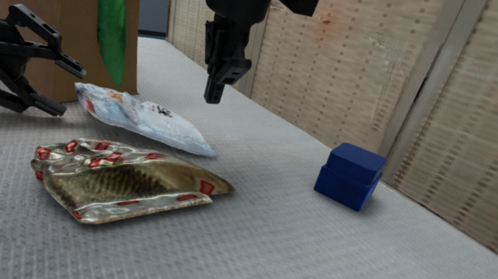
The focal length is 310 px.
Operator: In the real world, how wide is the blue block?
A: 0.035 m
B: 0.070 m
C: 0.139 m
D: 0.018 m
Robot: B
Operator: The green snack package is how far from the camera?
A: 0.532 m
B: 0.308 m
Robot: A
